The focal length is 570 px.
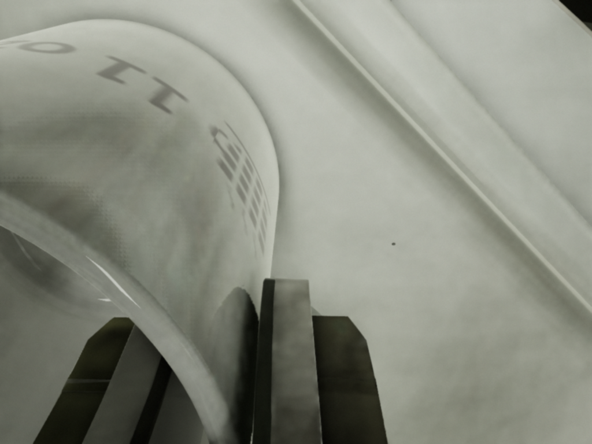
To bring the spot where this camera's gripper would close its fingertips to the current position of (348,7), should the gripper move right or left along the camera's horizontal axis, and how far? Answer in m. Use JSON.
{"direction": "right", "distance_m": 0.019}

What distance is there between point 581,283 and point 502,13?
0.228 feet

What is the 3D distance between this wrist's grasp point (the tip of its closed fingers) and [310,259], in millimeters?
76

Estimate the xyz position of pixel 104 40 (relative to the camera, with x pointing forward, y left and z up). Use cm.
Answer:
(10.5, 3.5, 3.4)

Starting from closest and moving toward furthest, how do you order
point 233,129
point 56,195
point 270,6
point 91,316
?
point 56,195 < point 233,129 < point 270,6 < point 91,316

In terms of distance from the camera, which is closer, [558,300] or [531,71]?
[531,71]

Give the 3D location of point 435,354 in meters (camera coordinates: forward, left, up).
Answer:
(0.176, -0.043, -0.041)

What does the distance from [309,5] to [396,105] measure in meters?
0.03

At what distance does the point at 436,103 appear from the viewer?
0.391ft

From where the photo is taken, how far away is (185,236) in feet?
0.22

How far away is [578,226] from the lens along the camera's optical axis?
132mm

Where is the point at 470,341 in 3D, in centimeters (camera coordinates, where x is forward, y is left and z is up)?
(17.4, -5.4, -3.7)

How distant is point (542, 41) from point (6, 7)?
0.13 metres

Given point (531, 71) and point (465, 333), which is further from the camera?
point (465, 333)

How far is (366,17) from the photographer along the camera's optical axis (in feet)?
0.37

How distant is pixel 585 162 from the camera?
0.512 feet

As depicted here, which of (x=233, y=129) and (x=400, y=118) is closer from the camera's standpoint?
(x=233, y=129)

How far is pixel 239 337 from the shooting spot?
69 millimetres

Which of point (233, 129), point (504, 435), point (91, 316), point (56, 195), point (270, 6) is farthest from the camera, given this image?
point (504, 435)

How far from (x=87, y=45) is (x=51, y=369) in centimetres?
7.8

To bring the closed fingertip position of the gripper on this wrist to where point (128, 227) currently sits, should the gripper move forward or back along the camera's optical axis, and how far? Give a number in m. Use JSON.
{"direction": "back", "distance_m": 0.030}

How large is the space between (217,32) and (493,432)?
0.15 m

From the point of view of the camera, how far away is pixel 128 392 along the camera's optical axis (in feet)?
0.20

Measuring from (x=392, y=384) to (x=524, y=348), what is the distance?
0.139ft

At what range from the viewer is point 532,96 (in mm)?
148

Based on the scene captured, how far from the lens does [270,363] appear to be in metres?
0.06

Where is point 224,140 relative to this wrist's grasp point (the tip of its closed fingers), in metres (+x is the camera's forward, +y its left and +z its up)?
(0.013, 0.004, 0.032)
